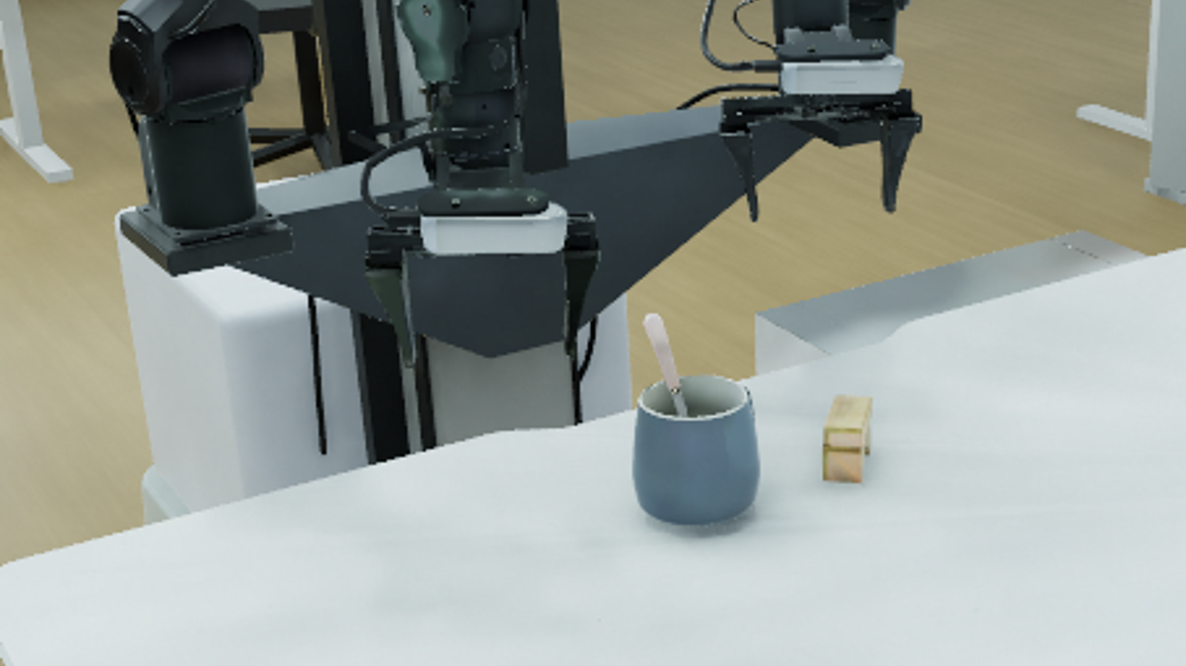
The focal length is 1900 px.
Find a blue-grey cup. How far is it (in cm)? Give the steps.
Position in the image: (672, 484)
Edge pixels: (632, 450), (756, 450)
Apparent size = 756 - 632 = 124 px
True size ≈ 8.9 cm
Depth = focal length × true size / apparent size = 1900 × 8.9 / 124 = 136.4 cm
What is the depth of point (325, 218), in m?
1.571
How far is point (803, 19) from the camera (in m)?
1.405
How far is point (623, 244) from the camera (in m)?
1.770
